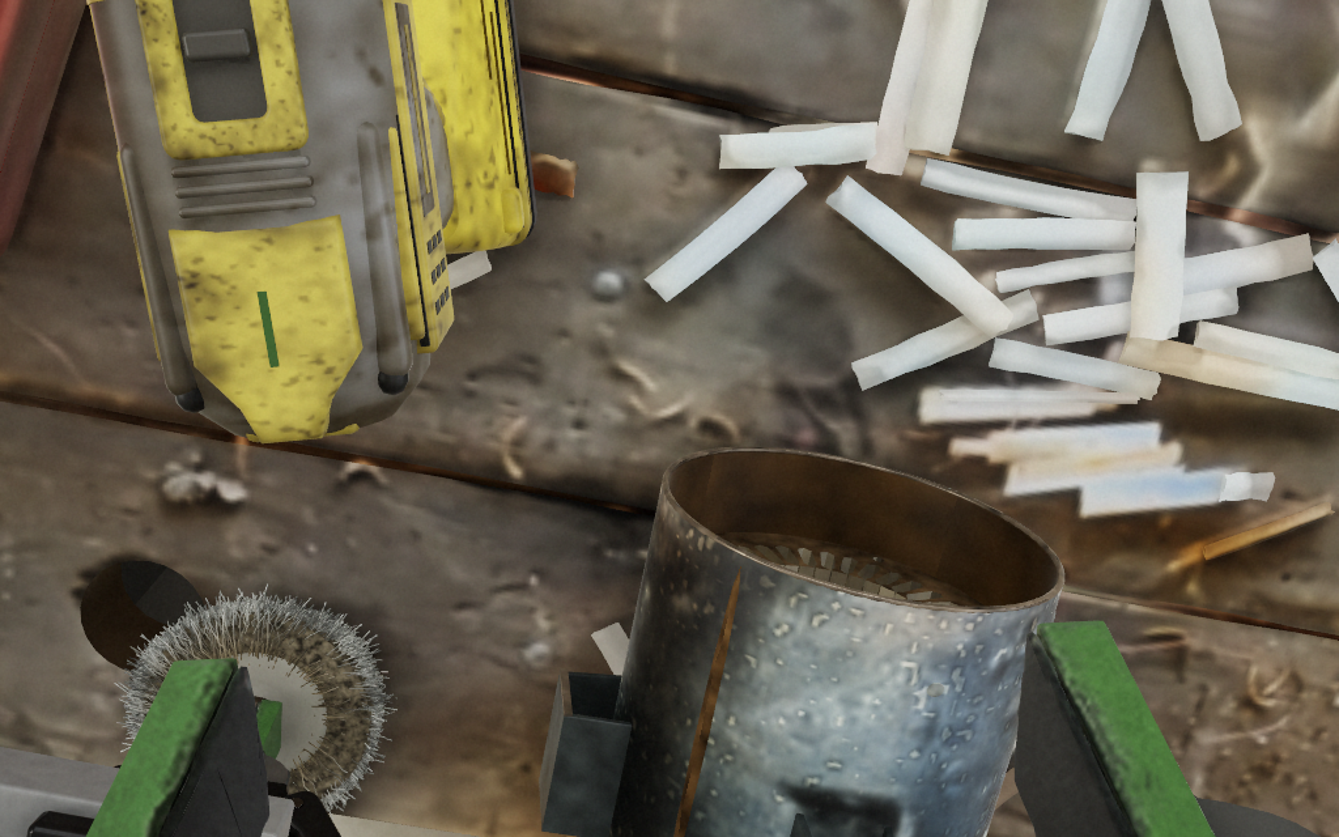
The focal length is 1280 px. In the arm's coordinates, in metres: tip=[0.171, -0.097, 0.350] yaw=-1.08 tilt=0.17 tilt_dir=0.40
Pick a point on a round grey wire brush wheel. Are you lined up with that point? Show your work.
Round grey wire brush wheel: at (334, 733)
Going straight down, the gripper lands at: (624, 249)
Offset right in the picture ≈ -0.122 m
Offset up in the picture ≈ -0.181 m
Picture right, in the arm's axes = (cos(yaw), sin(yaw)) = (cos(-1.08), sin(-1.08)) = (0.471, -0.882)
Picture up, in the arm's axes = (-sin(yaw), cos(yaw)) = (0.882, 0.471)
Move = offset right · picture right + offset up · picture up = -0.122 · (0.471, -0.882) + (-0.181) · (0.882, 0.471) = (-0.217, 0.022) m
New position = tip + move = (0.171, -0.097) + (-0.217, 0.022) = (-0.046, -0.075) m
Length of the move = √((-0.217)² + 0.022²) = 0.218 m
Lined up (within 0.02 m)? 0.218 ≥ 0.02, so no
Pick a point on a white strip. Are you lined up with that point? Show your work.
White strip: at (1152, 246)
Going straight down, the gripper lands at: (624, 249)
Offset right in the picture ≈ 0.190 m
Offset up in the picture ≈ -0.005 m
Picture right, in the arm's axes = (cos(yaw), sin(yaw)) = (cos(-1.08), sin(-1.08)) = (0.471, -0.882)
Picture up, in the arm's axes = (-sin(yaw), cos(yaw)) = (0.882, 0.471)
Move = offset right · picture right + offset up · picture up = 0.190 · (0.471, -0.882) + (-0.005) · (0.882, 0.471) = (0.085, -0.170) m
New position = tip + move = (0.171, -0.097) + (0.085, -0.170) = (0.256, -0.267) m
Length of the move = √(0.085² + (-0.170)²) = 0.190 m
Lined up (within 0.02 m)? 0.190 ≥ 0.02, so no
